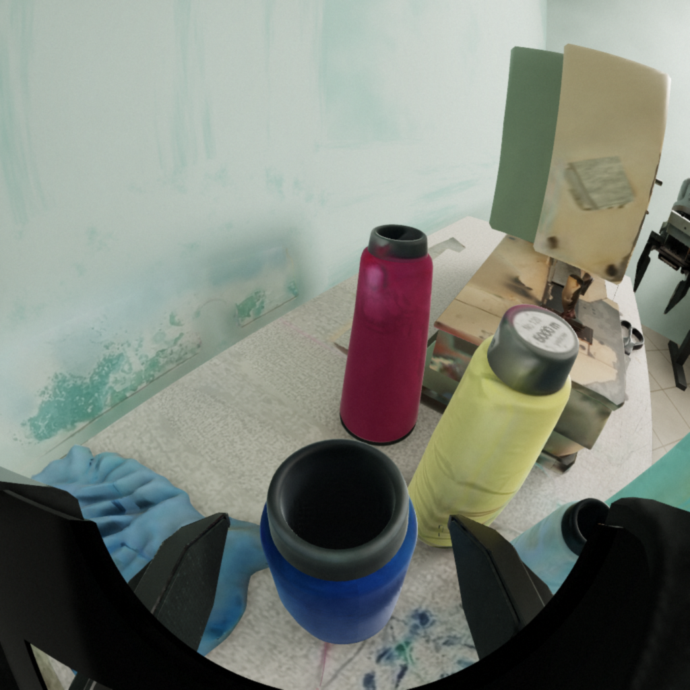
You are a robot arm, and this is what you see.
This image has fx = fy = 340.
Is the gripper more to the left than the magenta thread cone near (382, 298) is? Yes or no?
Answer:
Yes
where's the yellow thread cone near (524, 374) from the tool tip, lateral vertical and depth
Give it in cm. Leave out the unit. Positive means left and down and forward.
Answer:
-6.9, -4.3, +2.6
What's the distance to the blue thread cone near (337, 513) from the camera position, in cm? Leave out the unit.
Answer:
11.9
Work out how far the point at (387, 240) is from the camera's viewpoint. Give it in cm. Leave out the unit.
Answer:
18.6
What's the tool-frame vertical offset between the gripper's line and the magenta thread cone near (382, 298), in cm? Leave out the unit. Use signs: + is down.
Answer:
-5.9
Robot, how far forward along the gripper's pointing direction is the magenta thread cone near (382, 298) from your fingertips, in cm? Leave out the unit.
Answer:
12.1
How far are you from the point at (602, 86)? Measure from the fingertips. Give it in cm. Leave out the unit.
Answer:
28.0
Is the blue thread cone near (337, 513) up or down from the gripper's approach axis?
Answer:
down
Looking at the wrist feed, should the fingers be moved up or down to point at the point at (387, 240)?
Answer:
up
